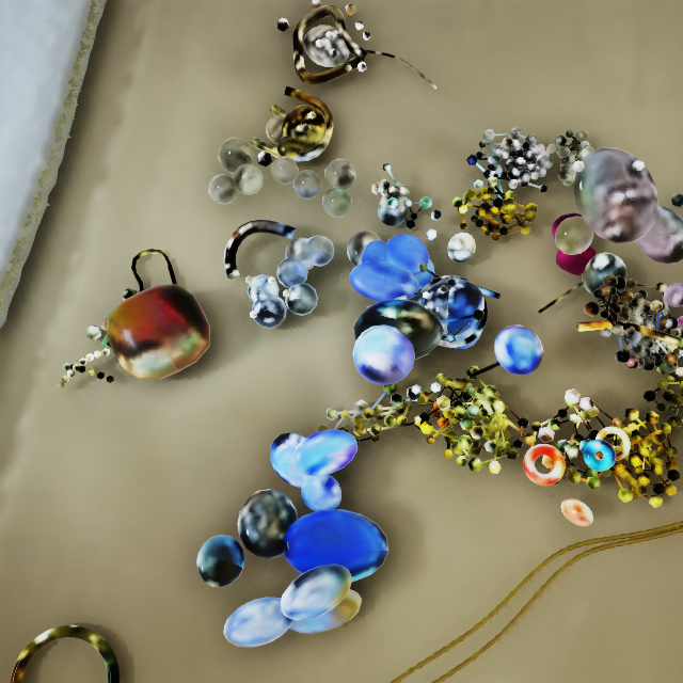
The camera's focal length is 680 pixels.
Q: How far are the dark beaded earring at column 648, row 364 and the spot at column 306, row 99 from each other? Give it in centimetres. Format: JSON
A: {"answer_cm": 10.0}
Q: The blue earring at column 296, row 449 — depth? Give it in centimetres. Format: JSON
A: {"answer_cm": 13.3}
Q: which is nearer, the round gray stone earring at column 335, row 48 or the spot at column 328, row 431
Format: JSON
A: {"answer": "spot at column 328, row 431"}
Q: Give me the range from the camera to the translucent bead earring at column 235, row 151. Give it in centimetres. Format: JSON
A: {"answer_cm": 15.6}
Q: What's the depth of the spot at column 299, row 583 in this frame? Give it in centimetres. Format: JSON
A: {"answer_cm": 12.4}
